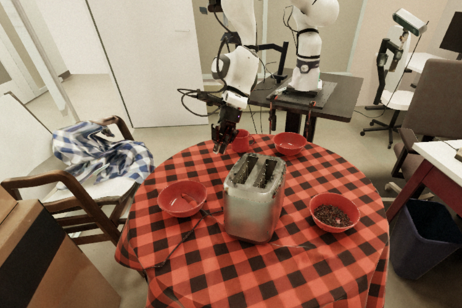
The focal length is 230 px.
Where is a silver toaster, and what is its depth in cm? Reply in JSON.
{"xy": [242, 191], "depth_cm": 59.1}
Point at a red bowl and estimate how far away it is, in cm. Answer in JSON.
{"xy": [168, 203], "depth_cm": 79.5}
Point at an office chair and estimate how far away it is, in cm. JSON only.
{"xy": [448, 84], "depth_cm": 149.4}
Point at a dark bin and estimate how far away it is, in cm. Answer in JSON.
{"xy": [414, 239], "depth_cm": 121.7}
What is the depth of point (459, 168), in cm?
103.4
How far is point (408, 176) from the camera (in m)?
1.416
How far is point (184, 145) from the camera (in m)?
2.568
